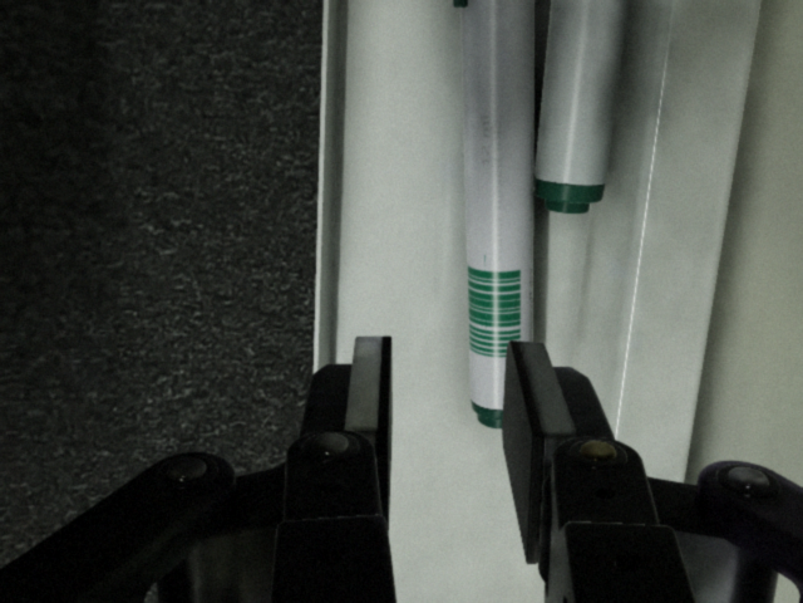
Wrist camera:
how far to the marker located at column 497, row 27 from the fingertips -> 8.9cm
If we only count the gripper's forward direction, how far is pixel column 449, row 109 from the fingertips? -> 8.0cm
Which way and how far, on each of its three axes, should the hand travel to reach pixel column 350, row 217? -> left 2.1cm, up 1.2cm and forward 7.1cm
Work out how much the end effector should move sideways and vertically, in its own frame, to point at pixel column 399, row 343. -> left 0.9cm and down 2.3cm
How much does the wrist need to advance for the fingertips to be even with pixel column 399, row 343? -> 7.3cm
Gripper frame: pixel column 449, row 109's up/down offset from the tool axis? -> up 3.7cm
